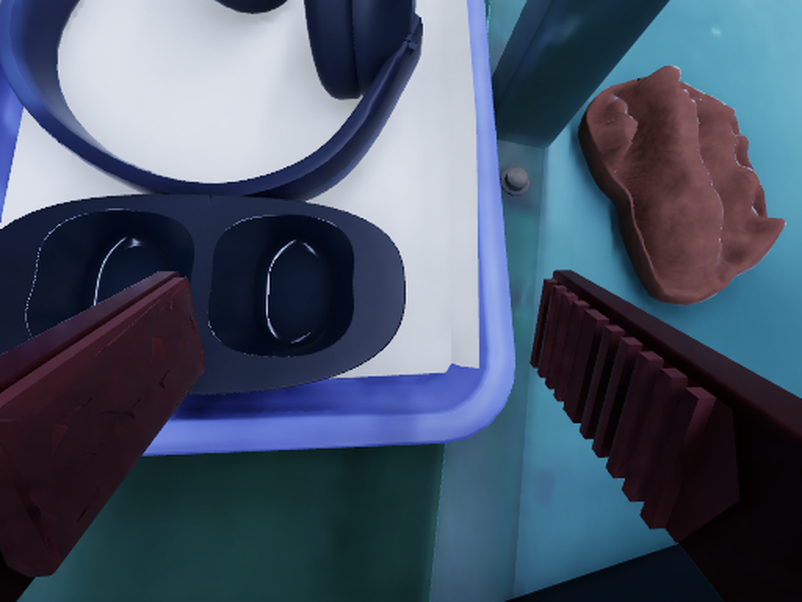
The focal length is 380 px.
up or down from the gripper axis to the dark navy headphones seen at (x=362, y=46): up
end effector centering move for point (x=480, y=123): right by 54mm / up by 45mm
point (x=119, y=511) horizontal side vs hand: left
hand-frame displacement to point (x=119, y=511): left by 113mm / down by 113mm / forward by 54mm
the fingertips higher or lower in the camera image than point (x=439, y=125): lower
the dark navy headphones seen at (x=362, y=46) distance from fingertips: 145mm
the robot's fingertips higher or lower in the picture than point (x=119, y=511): higher
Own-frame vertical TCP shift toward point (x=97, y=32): up
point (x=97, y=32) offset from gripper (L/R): left by 148mm
